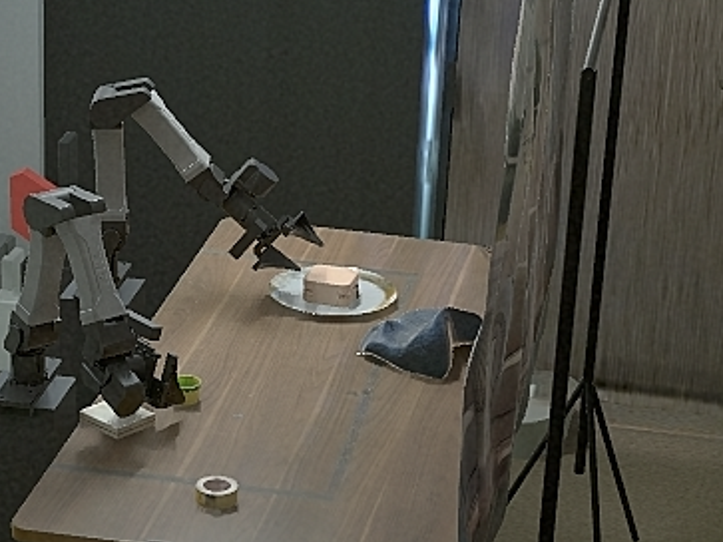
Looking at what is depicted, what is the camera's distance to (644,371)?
611.8 cm

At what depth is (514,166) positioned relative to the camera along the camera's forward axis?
11.033 feet

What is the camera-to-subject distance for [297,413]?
4.01 metres

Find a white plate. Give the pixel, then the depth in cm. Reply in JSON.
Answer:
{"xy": [383, 291], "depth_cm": 455.3}

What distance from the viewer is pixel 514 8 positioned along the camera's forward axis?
5.82 metres

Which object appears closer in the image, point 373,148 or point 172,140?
point 172,140

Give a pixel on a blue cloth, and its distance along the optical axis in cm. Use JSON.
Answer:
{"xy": [425, 353], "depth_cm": 416.2}

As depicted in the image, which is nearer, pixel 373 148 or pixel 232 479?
pixel 232 479

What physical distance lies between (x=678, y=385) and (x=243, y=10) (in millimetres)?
1581

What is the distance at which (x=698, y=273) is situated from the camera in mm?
5984

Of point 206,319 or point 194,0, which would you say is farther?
point 194,0

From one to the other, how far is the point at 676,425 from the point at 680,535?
2.090ft

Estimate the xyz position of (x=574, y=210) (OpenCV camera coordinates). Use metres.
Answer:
(0.329, -0.094, 3.395)

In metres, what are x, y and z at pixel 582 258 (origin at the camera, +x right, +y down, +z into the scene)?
(0.607, -0.036, 6.033)

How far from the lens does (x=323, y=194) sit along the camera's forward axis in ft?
19.88

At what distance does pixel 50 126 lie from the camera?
6.14 meters

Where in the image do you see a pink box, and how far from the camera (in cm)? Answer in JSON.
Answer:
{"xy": [325, 285], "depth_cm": 446.3}

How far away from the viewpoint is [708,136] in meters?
5.84

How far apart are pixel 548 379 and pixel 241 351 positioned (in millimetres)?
1920

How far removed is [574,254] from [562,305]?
90 millimetres
